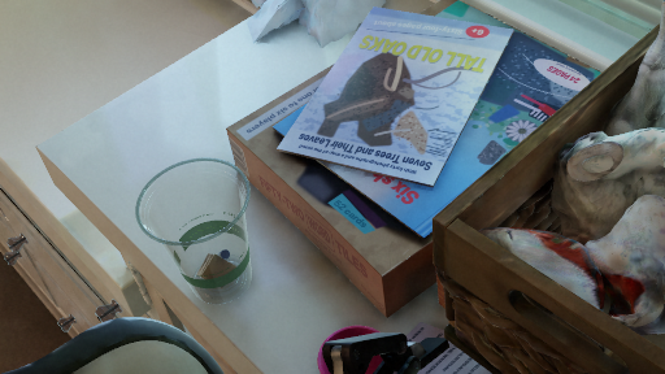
* **farthest of the flat box at (382,277) and pixel (525,357):** The flat box at (382,277).
* **larger camera distance the lilac picture book at (400,113) or pixel (213,60):** Pixel (213,60).
* **farther of pixel (30,269) and pixel (394,273):** Pixel (30,269).
* **nearer to lens (pixel (342,183) / pixel (659,48)):** Pixel (659,48).
* **estimated 3D distance, pixel (408,87) to pixel (30,269):** 143 centimetres.
* **true distance the clear cup at (201,216) to the lilac picture book at (400,113):** 21 centimetres.
